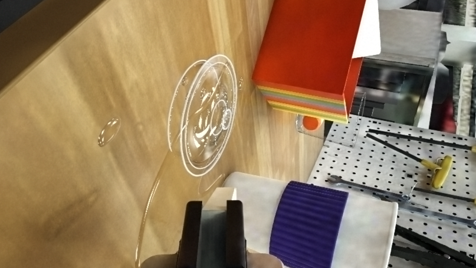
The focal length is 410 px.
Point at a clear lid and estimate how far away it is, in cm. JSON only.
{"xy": [210, 85], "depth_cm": 30.0}
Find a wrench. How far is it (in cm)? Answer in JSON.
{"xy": [393, 195], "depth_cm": 84.3}
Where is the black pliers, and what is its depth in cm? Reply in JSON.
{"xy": [450, 262], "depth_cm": 67.6}
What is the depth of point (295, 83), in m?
0.408
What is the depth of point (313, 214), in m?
0.362
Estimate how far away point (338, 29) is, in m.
0.410
